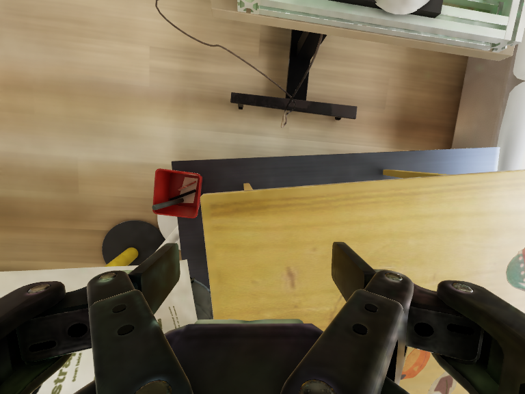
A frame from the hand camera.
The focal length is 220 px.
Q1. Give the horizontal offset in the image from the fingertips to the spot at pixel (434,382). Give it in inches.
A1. Right 8.9 in.

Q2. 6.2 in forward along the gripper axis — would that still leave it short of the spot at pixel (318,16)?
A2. Yes.

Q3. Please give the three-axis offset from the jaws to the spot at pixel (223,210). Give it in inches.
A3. Left 1.4 in, then up 0.2 in, then forward 3.6 in.

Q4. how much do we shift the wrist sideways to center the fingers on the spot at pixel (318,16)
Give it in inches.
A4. Right 4.0 in.

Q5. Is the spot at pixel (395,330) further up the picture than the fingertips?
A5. No.

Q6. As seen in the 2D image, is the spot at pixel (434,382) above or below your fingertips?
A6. Below.

